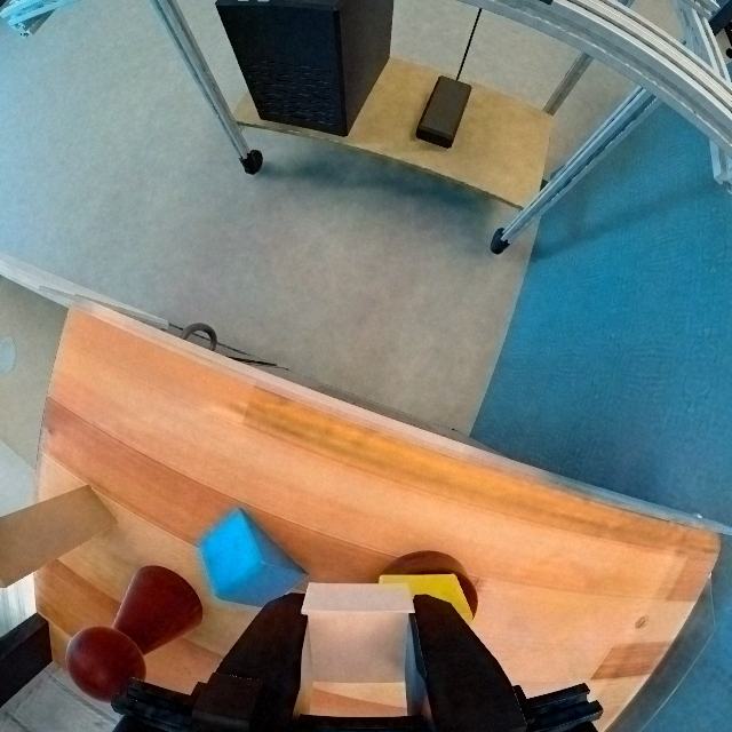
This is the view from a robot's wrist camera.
**Question:** What's the range from the camera to the small wood block at pixel <353, 615>, in centimetres? Answer in JSON.
**Answer:** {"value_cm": 7.8}

**Question:** Distance from the small wood block at pixel <353, 615> to the blue block at pixel <236, 569>, in centimetres? Answer in JSON.
**Answer:** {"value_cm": 6.5}

**Question:** From this vantage point, how far off is the blue block at pixel <236, 569>, in centimetres? Answer in JSON.
**Answer:** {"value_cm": 12.1}

**Question:** Taking 7 centimetres as the threshold, is the elongated wooden block at pixel <49, 528> beyond it from the camera? Answer in JSON.
**Answer:** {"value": true}

**Question:** Of the two, point <478, 528> and point <292, 691>, which one is farther back? Answer in JSON.
**Answer:** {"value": "point <478, 528>"}

**Question:** Is point <86, 257> further away from the camera than point <662, 615>? Answer in JSON.
**Answer:** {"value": true}

